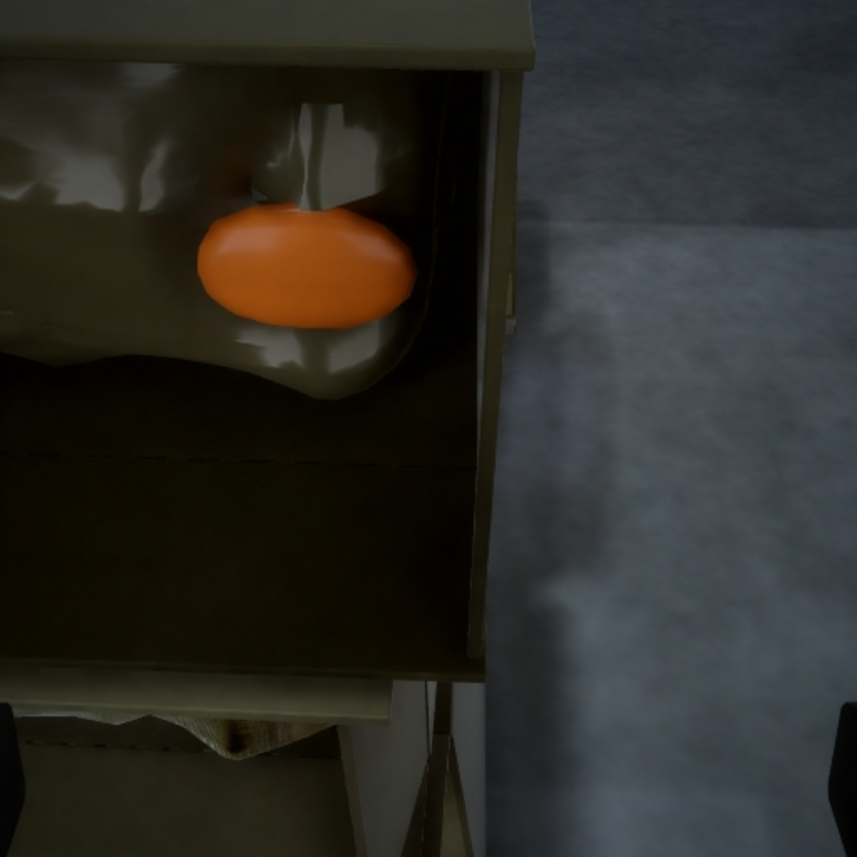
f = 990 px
Operator: What move in the gripper's own frame would carry the fingertips to pixel (158, 89) in centimetres? Tell me briefly.
Robot: Should be 4.2 cm to the left, 7.4 cm up and 6.2 cm forward.
Operator: What move in the gripper's own frame would carry the fingertips to pixel (362, 198) in centimetres? Tell me briefly.
Robot: Should be 1.1 cm to the left, 5.6 cm up and 6.9 cm forward.
Operator: how far from pixel (638, 407) are the gripper tips right now
Use centimetres. Tell me briefly.
Robot: Something like 40.1 cm.
